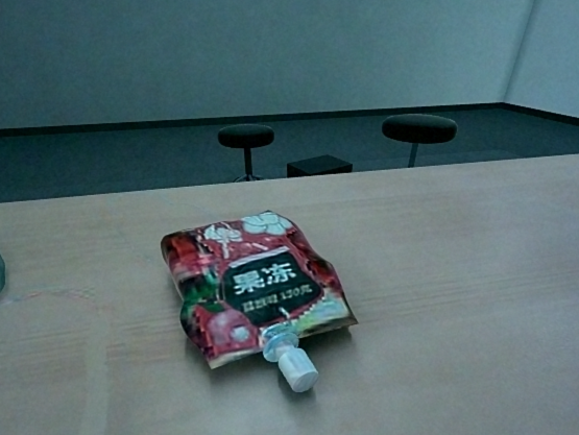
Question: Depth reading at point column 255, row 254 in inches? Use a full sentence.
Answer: The z-distance from the camera to point column 255, row 254 is 7.8 inches.

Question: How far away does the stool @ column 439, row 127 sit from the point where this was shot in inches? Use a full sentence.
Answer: The estimated depth of the stool @ column 439, row 127 from the camera is 57.0 inches.

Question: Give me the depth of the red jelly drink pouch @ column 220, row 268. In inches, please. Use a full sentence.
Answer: From where the picture was taken, the red jelly drink pouch @ column 220, row 268 is about 7.5 inches away.

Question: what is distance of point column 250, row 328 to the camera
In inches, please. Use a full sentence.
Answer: The camera is separated from point column 250, row 328 by 6.5 inches.

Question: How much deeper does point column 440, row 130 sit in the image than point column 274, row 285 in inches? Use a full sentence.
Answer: The range offset of point column 440, row 130 beyond point column 274, row 285 is 49.6 inches.

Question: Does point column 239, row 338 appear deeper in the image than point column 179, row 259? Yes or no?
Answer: No

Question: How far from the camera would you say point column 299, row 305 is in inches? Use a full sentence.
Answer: The distance from the camera to point column 299, row 305 is 7.0 inches.

